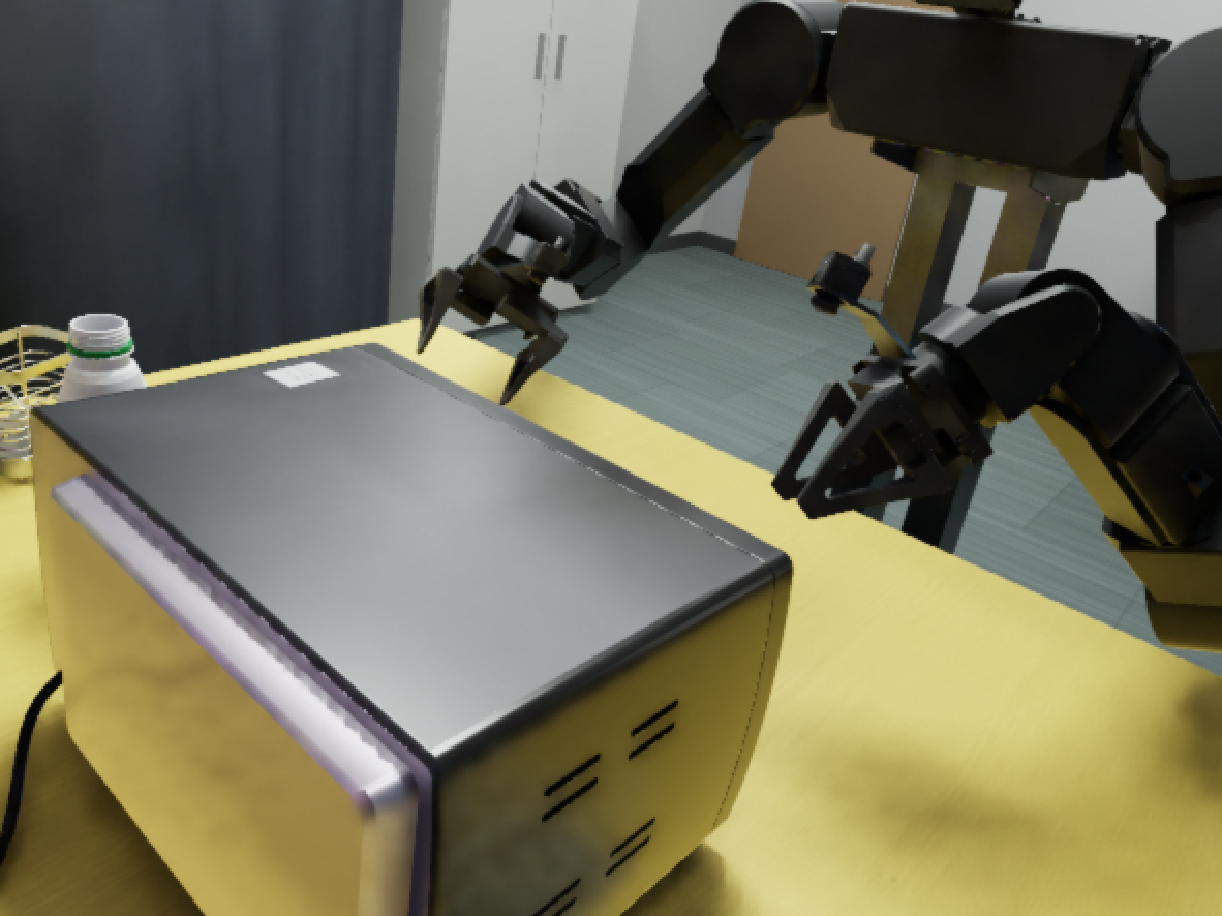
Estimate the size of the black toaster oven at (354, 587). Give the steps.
Real size ≈ 36.7 cm
Endpoints: (172, 382), (632, 901)
Size in pixels = √((632 - 172)² + (901 - 382)²) = 694 px
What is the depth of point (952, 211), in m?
1.024
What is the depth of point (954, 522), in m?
1.115
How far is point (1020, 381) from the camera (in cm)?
53.9
